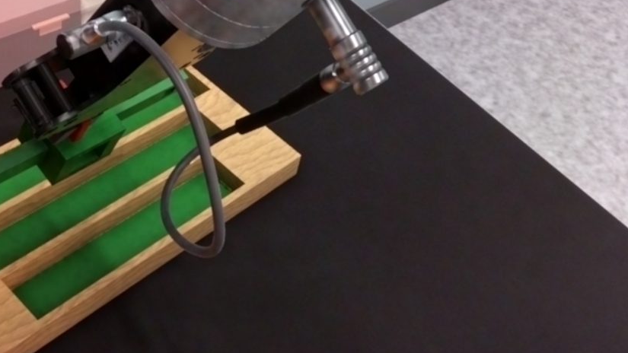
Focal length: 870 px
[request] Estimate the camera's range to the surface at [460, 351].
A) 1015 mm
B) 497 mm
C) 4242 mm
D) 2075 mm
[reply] B
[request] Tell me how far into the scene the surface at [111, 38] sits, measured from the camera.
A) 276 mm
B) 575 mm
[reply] A
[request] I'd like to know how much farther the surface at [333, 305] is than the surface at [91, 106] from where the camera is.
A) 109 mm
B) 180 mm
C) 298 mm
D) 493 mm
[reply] B
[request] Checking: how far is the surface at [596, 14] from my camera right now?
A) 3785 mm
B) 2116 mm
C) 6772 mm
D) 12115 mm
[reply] B
